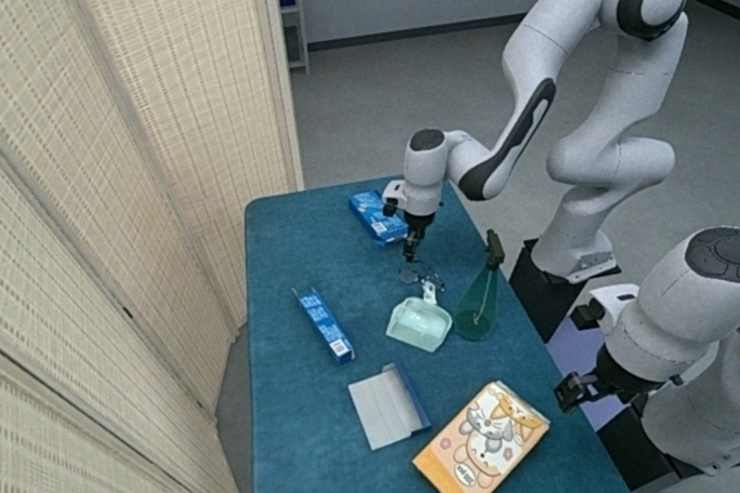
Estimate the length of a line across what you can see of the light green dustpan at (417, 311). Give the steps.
Physical size ≈ 14.4 cm
Opposite edges: (398, 304), (451, 324)
Apparent size = √((451 − 398)² + (324 − 304)²) = 57 px
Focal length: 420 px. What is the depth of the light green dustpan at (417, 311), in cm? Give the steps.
Depth = focal length × physical size / apparent size = 420 × 14.4 / 57 = 106.1 cm
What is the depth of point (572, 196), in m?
1.04
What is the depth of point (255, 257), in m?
1.29
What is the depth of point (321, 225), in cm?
136.4
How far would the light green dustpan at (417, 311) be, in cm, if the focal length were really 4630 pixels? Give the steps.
Depth = focal length × physical size / apparent size = 4630 × 14.4 / 57 = 1169.7 cm
